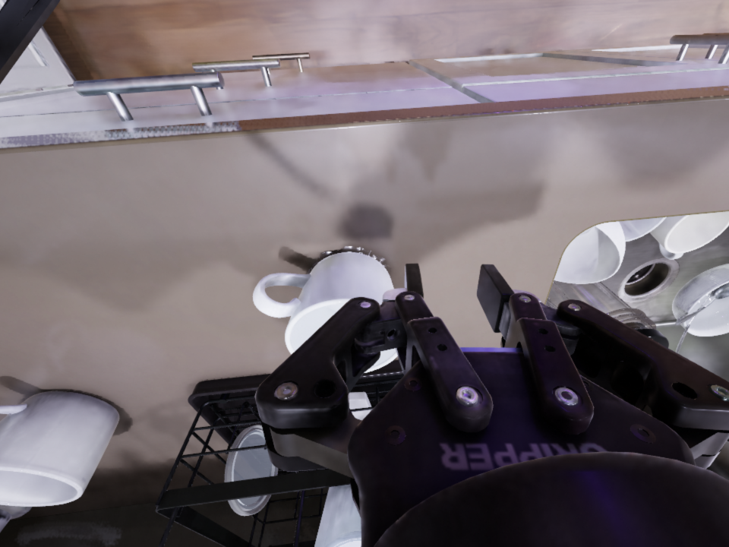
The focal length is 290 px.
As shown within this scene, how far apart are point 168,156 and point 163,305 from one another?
0.148 metres

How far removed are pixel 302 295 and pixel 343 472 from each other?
0.510 feet

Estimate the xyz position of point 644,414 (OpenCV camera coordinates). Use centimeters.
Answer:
(7.4, 3.7, 6.8)

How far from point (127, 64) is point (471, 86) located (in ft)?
3.595

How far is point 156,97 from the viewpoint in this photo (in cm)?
46.3

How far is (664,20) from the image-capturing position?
795 millimetres

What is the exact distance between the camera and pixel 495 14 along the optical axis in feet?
2.711

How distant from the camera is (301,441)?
0.264ft

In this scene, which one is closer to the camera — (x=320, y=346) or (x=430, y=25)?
(x=320, y=346)

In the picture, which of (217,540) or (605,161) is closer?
(605,161)

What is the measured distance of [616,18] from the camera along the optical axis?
803mm

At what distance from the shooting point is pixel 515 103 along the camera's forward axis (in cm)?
20.6

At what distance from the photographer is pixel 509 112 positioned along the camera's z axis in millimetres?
188

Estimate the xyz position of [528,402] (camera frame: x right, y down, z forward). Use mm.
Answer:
(46, 35, 74)

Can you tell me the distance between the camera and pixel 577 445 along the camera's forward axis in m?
0.062

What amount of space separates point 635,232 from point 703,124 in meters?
0.248

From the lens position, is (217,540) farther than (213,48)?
No

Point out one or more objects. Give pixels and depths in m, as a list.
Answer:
- drawer (339, 81): 0.480 m
- white mug (8, 467): 0.316 m
- black dish rack (225, 406): 0.405 m
